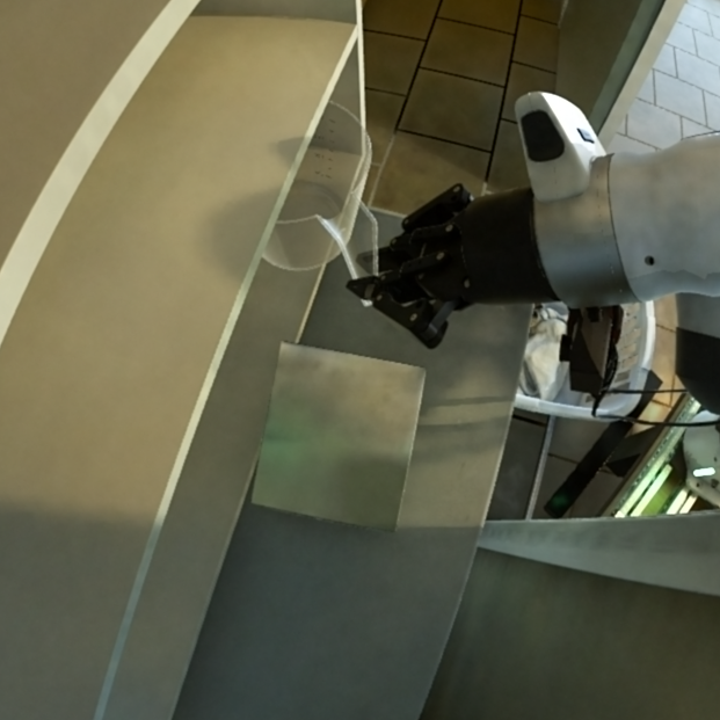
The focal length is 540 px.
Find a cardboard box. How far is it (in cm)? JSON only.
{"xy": [328, 436], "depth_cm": 37.4}
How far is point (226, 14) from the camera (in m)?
0.409
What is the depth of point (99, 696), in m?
0.260
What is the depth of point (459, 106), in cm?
157.0
